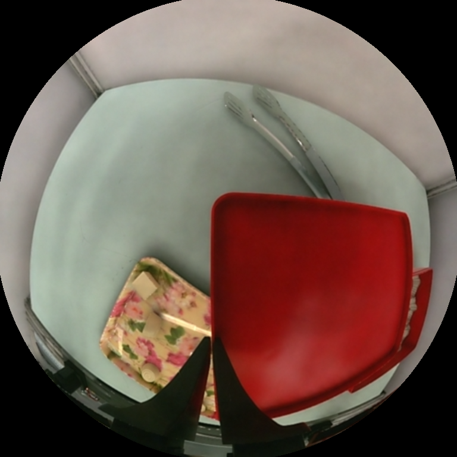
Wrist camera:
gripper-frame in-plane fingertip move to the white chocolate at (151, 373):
103 mm to the left, 151 mm down.
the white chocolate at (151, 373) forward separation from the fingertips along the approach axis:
25 mm.
